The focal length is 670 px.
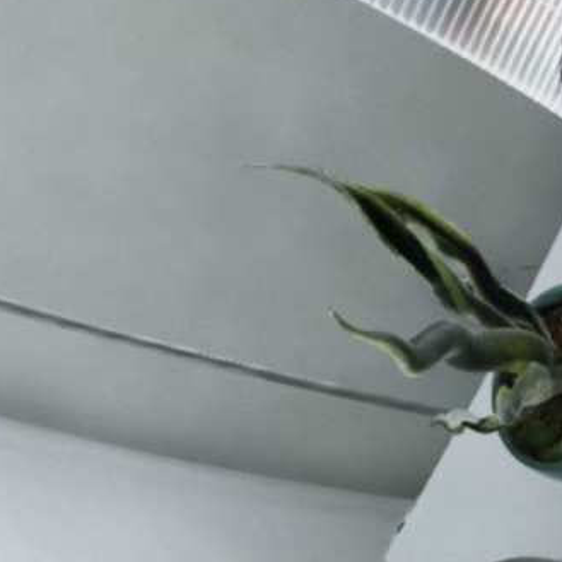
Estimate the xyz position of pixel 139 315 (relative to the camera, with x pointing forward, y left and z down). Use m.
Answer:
(0.939, 0.203, 0.049)

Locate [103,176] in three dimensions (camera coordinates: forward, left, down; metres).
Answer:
(0.853, 0.236, -0.137)

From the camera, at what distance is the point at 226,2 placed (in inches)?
31.73

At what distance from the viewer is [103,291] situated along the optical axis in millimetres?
912

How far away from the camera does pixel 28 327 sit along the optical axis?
0.90 m

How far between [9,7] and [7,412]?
0.58 m

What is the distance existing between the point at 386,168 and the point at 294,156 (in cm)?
14.2

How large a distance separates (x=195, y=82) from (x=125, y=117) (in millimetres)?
101

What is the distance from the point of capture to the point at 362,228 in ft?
3.21

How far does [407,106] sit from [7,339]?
66.3cm

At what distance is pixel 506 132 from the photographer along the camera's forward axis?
0.98 meters

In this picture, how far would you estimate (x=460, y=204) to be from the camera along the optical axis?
1.00 m

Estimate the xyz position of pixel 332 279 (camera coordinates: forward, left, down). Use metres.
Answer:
(0.996, -0.077, -0.003)

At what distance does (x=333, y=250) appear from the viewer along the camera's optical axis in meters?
0.98

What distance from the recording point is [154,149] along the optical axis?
2.812 ft

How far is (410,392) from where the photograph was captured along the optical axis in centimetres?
111.7
